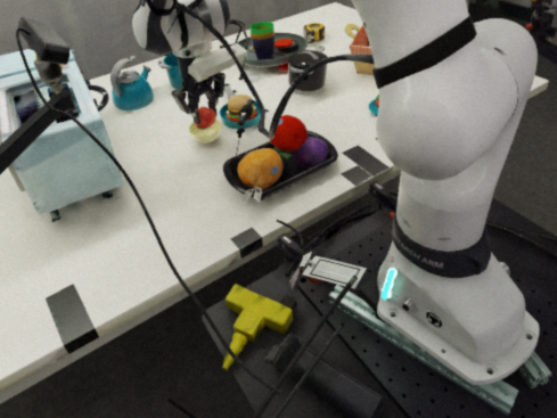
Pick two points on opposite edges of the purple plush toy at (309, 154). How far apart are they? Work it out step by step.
Real span ≈ 7.6 cm
Edge pixels: (298, 164), (324, 142)
Span in pixels = sqrt((324 - 298)^2 + (164 - 142)^2) = 34 px
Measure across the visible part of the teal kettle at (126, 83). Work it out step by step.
Real span ≈ 10.3 cm
Edge pixels: (111, 86), (147, 81)
Span in pixels = sqrt((147 - 111)^2 + (86 - 81)^2) = 36 px
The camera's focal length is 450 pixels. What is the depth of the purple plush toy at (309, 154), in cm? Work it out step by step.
Depth = focal length * real span / span in pixels = 450 * 7.6 / 34 = 100.6 cm
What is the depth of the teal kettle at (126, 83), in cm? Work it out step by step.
Depth = focal length * real span / span in pixels = 450 * 10.3 / 36 = 128.8 cm
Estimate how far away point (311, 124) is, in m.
1.16
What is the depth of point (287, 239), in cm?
79.2
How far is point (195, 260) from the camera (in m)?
0.83
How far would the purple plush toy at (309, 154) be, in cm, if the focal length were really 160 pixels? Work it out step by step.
Depth = focal length * real span / span in pixels = 160 * 7.6 / 34 = 35.8 cm
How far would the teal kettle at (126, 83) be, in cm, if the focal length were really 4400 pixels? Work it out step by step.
Depth = focal length * real span / span in pixels = 4400 * 10.3 / 36 = 1258.9 cm
